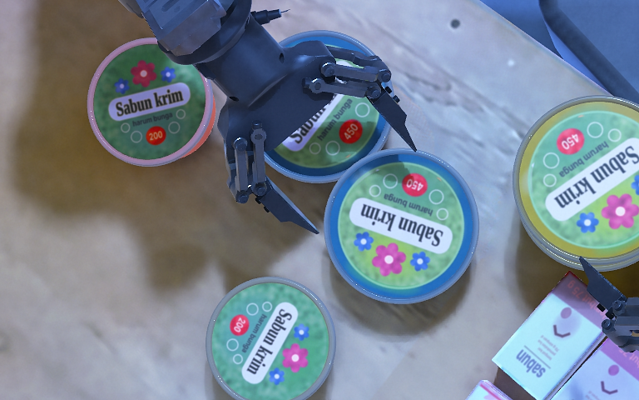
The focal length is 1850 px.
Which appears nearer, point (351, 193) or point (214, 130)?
point (351, 193)

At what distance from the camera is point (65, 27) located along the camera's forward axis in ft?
4.848

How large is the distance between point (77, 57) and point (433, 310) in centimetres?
35.0

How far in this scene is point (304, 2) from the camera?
1.440m

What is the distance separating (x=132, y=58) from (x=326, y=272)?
22.0cm

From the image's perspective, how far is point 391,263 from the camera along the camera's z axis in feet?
4.408

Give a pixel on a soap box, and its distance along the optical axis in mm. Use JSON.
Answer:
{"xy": [553, 337], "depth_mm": 1317}

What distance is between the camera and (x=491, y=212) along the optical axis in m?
1.395

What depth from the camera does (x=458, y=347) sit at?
4.559 feet

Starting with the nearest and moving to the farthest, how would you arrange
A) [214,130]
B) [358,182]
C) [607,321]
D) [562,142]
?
1. [607,321]
2. [562,142]
3. [358,182]
4. [214,130]

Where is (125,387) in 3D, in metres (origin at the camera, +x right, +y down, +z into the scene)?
(-0.151, 0.146, 1.438)

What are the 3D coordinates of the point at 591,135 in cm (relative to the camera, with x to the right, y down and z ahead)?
(18.6, -4.4, 126.3)

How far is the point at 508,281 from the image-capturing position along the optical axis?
1387mm

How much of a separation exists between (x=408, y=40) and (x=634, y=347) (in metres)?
0.403

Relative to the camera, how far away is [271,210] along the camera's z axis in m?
1.277

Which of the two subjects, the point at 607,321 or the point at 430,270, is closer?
the point at 607,321

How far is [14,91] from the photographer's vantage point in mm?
1481

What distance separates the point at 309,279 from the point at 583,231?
24.9cm
